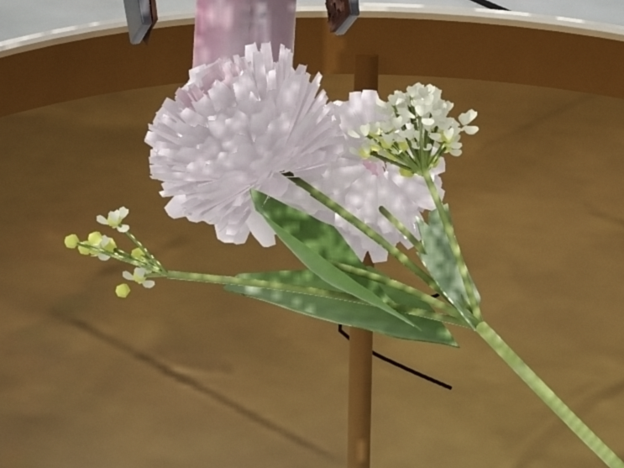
So how far away from us is point (337, 175) in this picture?
A. 1161 millimeters
B. 1893 millimeters
C. 3087 millimeters
=> A
Does the gap between the lens and point (427, 328) exceed 800 millimeters?
A. No
B. Yes
=> B
So how far away from us is the pale pink flowers seen at (270, 121) in this picture?
A. 2229 millimeters
B. 4614 millimeters
C. 1077 millimeters
D. 520 millimeters
=> C
Depth estimate for point (370, 117), please.
A. 653 millimeters
B. 1177 millimeters
=> B
depth of point (366, 138)
A. 1140 millimeters
B. 2137 millimeters
=> A
Give me the range from the camera to point (184, 189).
A. 1968 millimeters
B. 1096 millimeters
=> B
